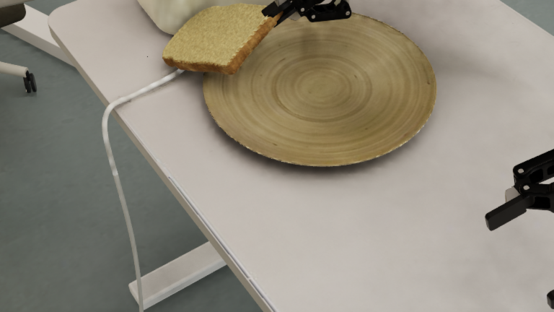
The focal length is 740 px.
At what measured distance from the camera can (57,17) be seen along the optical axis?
110.8 cm

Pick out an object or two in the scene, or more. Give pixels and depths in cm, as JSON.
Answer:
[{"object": "bread", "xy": [231, 28], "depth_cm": 96.1}]

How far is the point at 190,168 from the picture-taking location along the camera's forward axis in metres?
0.902

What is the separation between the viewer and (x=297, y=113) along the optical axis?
95.5 centimetres

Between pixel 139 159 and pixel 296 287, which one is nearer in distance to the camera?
pixel 296 287

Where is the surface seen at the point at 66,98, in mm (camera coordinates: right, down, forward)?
(-583, -159, 2064)

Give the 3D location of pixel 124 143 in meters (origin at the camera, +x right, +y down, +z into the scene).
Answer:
(-0.399, -0.033, 1.946)

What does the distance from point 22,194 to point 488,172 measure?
1.288m

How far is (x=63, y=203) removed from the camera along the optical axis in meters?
1.811

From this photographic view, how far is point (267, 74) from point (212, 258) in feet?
2.443

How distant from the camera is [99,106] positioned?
2.041 metres

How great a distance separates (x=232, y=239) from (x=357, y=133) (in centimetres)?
21.1

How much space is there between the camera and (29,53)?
2198mm

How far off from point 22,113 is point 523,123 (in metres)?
1.478

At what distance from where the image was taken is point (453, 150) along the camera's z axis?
3.013 feet

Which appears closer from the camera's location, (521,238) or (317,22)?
(521,238)

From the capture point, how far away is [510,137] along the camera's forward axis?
932mm

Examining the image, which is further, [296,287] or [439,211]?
[439,211]
